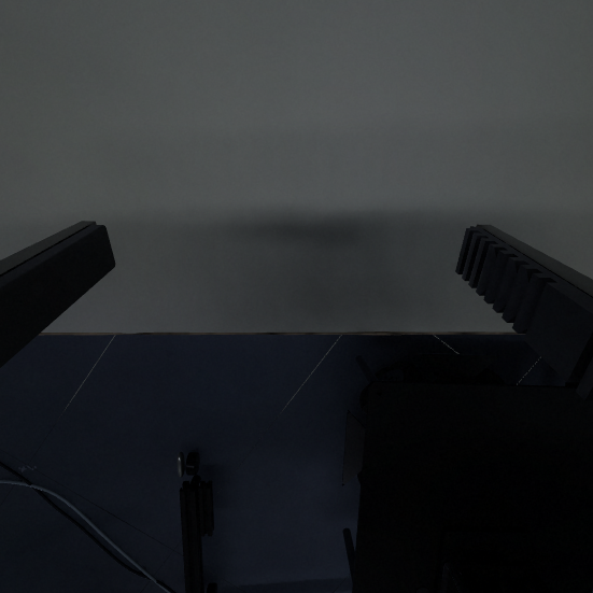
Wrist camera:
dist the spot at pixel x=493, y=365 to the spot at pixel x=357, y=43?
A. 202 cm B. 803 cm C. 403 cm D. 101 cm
D
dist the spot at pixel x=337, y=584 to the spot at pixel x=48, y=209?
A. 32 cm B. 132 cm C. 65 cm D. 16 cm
B
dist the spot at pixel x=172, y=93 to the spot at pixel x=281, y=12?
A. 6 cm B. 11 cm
A
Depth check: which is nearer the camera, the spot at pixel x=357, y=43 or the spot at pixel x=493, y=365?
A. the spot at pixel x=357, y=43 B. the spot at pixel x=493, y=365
A
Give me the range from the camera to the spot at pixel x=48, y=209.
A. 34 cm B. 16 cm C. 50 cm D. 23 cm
B
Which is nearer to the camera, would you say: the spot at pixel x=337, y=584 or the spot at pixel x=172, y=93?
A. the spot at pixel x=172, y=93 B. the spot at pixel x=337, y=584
A
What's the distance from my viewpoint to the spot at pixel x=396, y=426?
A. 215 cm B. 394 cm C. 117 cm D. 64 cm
D
